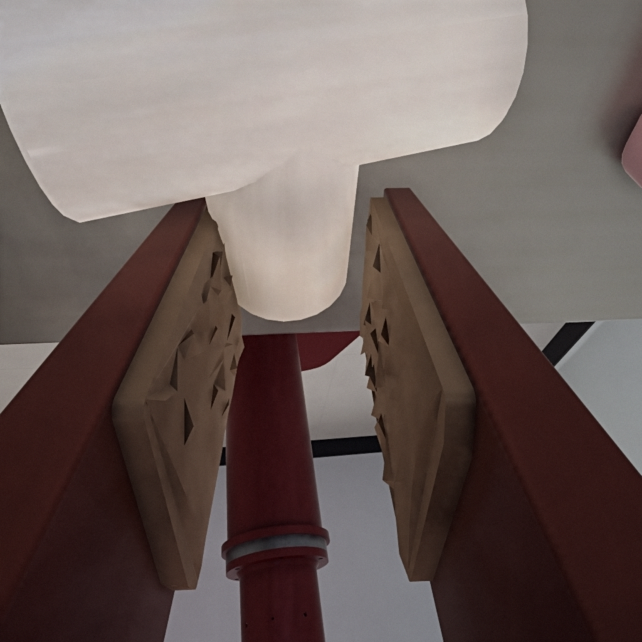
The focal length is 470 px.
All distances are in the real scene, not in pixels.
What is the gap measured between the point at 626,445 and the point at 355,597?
1.041m

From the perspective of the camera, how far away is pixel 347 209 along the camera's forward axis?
53 millimetres

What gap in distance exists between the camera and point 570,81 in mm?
108

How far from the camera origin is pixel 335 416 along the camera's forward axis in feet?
6.182

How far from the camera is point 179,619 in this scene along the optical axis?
156.6 centimetres

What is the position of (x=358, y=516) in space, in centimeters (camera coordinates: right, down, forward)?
(15.1, 77.9, 185.5)

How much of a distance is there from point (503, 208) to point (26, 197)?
126mm

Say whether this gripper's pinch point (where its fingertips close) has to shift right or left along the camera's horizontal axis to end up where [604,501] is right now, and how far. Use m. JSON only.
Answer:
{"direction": "right", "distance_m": 0.016}

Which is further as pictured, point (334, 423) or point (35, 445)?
point (334, 423)

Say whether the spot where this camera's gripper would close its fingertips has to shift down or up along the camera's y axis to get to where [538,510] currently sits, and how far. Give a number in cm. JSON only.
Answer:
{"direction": "down", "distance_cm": 1.6}

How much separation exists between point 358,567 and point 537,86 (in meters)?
1.900

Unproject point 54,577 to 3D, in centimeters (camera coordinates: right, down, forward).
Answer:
(-1.3, 1.2, 2.2)

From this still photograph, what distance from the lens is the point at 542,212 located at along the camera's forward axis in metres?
0.139

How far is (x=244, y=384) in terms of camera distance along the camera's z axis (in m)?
0.720

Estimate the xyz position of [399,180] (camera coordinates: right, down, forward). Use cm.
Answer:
(2.1, -3.7, 12.3)

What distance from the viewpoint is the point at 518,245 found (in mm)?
149

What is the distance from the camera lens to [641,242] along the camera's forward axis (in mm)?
156

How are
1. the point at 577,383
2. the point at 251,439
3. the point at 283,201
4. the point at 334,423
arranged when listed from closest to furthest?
the point at 283,201 → the point at 251,439 → the point at 577,383 → the point at 334,423

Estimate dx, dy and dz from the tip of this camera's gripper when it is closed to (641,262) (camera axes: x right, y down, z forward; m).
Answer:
(0.116, -0.014, 0.097)

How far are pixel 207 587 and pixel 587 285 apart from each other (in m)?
1.813

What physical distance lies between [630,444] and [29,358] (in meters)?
1.745

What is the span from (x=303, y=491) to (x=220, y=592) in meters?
1.276

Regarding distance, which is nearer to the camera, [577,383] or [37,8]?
[37,8]

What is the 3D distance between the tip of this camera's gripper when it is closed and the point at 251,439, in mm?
626

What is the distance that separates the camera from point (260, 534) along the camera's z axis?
573mm

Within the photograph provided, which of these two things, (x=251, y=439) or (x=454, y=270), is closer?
(x=454, y=270)

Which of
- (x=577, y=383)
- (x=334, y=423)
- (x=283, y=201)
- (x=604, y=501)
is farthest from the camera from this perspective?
(x=334, y=423)
